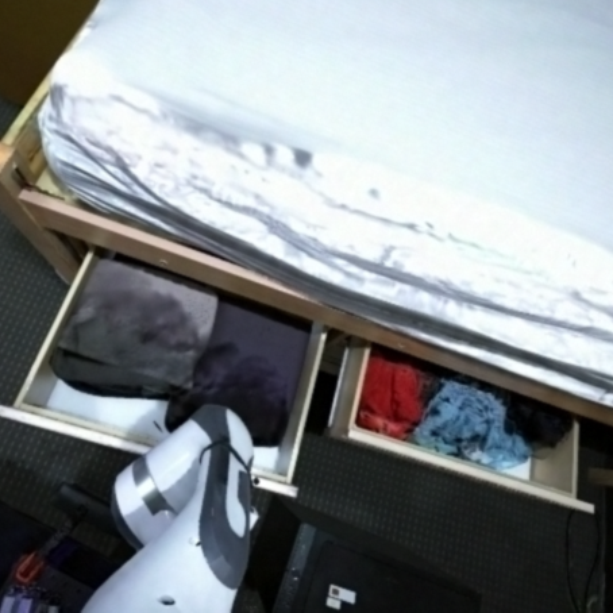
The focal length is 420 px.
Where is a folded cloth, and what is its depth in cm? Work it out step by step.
Position in the image: (161, 350)
Opposite edges: (68, 314), (206, 349)
Size in the image = sqrt((206 - 68)**2 + (349 - 314)**2) = 142 px
Actual size ~ 31.4 cm
Depth = focal length * actual size / size in the image = 420 * 31.4 / 142 = 92.9 cm
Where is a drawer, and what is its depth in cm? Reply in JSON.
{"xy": [558, 480], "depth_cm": 105.9}
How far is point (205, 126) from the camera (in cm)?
55.5
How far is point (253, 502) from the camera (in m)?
1.504
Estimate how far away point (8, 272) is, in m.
1.585
